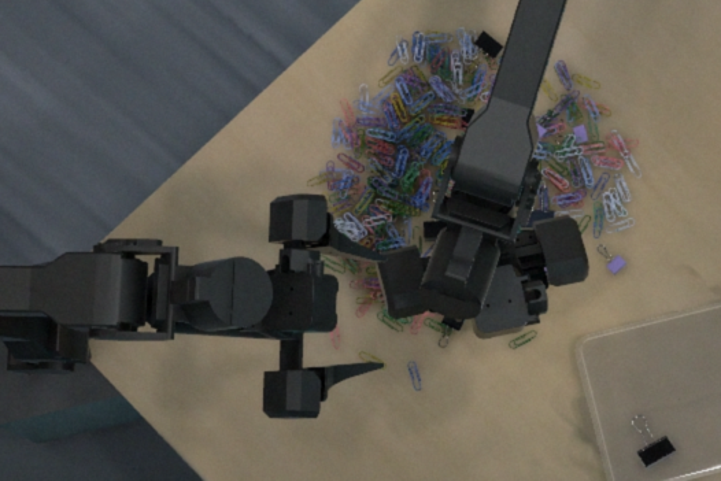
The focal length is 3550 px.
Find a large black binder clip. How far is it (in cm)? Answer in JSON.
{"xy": [651, 455], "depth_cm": 331.6}
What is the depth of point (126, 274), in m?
2.88
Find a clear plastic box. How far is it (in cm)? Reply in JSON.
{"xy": [616, 367], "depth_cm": 334.0}
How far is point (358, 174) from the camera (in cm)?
337.1
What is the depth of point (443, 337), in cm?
334.8
